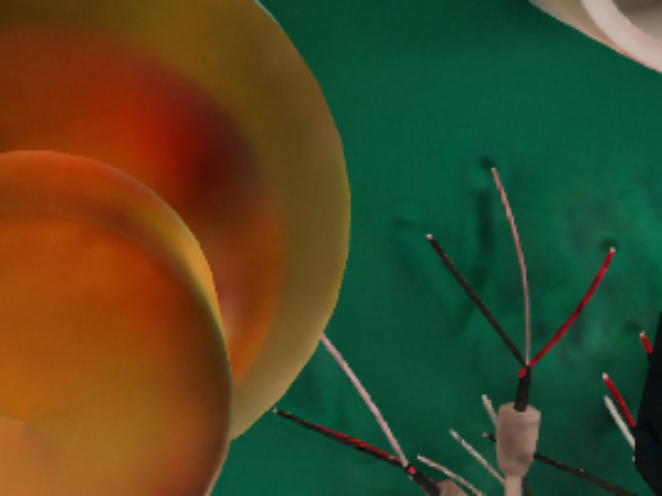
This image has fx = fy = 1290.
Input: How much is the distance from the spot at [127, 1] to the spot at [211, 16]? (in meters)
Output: Around 0.010 m.
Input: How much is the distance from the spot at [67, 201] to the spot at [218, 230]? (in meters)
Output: Around 0.031 m.
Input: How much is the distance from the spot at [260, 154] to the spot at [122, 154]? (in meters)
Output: Around 0.019 m.
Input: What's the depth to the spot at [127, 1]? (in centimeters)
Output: It's 13.3 cm away.
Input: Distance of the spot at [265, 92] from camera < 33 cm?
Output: yes
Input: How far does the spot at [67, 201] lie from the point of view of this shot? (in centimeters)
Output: The camera is 10.0 cm from the spot at [67, 201].
